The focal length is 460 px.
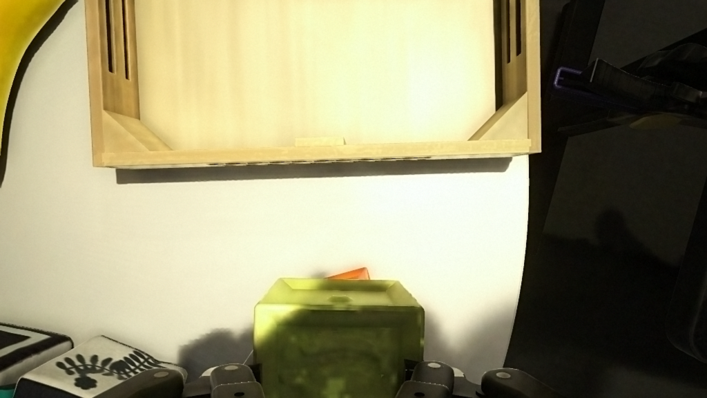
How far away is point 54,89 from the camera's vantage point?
34.0cm

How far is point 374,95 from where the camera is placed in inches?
13.01

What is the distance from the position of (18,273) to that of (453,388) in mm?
353

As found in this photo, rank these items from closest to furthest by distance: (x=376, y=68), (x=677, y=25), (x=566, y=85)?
(x=376, y=68) → (x=566, y=85) → (x=677, y=25)

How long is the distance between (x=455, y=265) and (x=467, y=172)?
69mm

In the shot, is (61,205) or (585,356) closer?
(61,205)

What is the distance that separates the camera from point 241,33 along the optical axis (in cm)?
33.1

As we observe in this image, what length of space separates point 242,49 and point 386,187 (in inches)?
5.66

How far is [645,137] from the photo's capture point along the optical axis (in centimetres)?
105.4

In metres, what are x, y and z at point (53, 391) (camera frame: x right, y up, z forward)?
(-0.174, -0.111, 0.267)

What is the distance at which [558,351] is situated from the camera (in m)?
1.072

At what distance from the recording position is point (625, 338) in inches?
42.09

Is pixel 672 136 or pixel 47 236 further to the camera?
pixel 672 136

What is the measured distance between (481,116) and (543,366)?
3.073ft

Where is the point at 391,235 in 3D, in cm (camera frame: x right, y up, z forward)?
(2.8, -2.7, 33.9)

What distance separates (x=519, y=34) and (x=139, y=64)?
264 mm

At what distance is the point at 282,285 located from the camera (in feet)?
0.609

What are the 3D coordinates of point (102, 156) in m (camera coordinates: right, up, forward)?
(-0.156, 0.026, 0.287)

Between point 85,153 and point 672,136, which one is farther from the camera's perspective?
point 672,136

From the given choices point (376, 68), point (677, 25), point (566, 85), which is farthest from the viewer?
point (677, 25)

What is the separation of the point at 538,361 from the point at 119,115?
1058 mm

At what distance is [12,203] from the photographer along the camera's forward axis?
34.4 centimetres

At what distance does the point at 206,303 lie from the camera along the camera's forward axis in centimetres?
34.4
